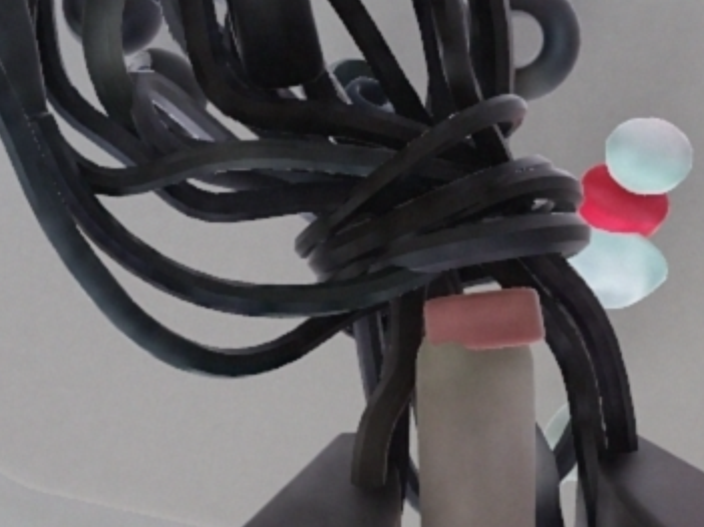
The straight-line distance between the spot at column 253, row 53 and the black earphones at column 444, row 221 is 0.7 in.
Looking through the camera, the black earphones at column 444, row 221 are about 3.7 in away.
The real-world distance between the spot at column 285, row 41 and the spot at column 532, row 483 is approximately 1.3 in.
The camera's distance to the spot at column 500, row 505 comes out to 3.7 in.
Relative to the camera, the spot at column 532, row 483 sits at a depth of 3.8 in.
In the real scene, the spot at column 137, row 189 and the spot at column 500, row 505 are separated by 1.2 in, point to point.
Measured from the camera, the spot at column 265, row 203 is 3.8 in away.
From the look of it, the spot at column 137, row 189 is 3.8 in from the camera.
